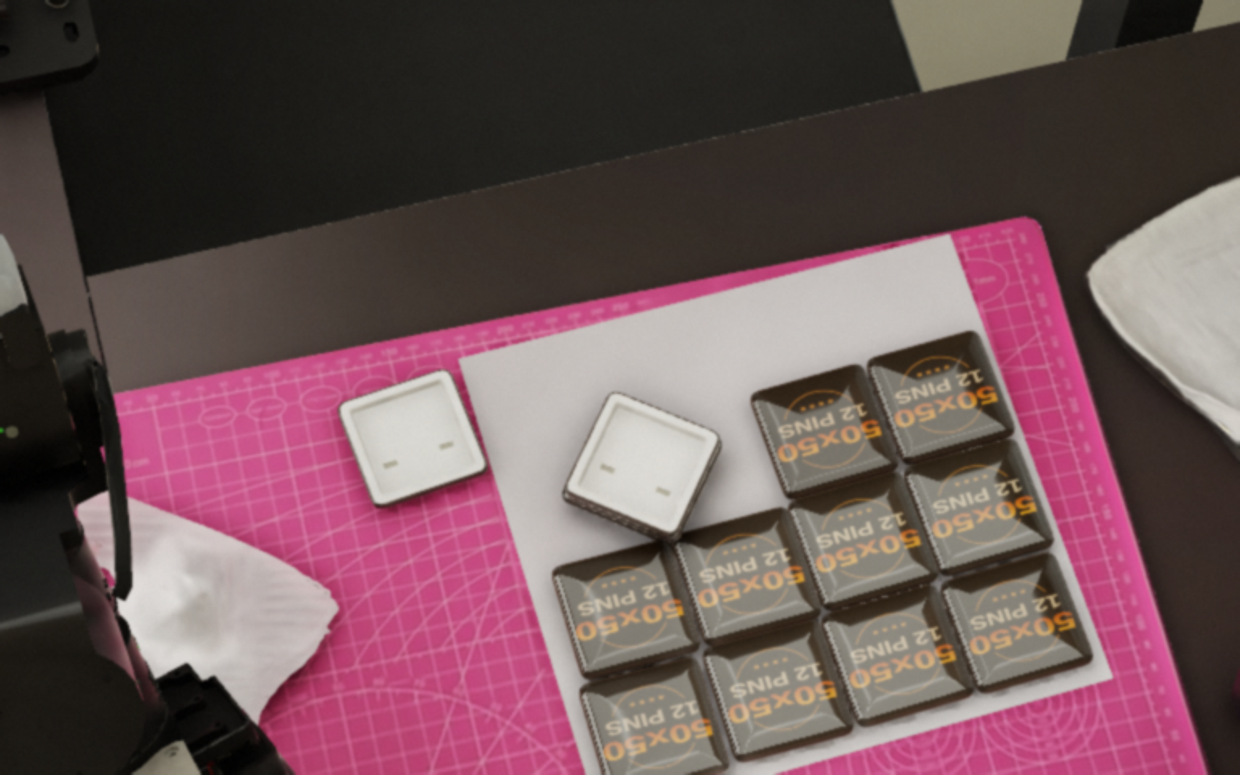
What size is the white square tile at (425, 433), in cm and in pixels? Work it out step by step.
Real span: about 5.0 cm
Opposite edges: (355, 457), (469, 419)
Span in the image = sqrt((469 - 355)^2 + (457 - 419)^2) = 120 px
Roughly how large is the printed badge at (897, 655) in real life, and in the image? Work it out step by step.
Real span: about 5.0 cm
Opposite edges: (839, 675), (955, 636)
Span in the image = sqrt((955 - 839)^2 + (675 - 636)^2) = 122 px
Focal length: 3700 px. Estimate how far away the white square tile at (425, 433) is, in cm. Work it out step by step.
Depth = focal length * real span / span in the image = 3700 * 5.0 / 120 = 154.2 cm
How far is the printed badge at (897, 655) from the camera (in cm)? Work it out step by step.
Depth = focal length * real span / span in the image = 3700 * 5.0 / 122 = 151.6 cm
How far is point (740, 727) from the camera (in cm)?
148.3
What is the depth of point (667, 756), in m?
1.477
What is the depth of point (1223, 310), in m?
1.571
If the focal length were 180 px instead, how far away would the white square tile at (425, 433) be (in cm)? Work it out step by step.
Depth = focal length * real span / span in the image = 180 * 5.0 / 120 = 7.5 cm
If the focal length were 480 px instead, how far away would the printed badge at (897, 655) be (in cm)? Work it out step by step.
Depth = focal length * real span / span in the image = 480 * 5.0 / 122 = 19.7 cm
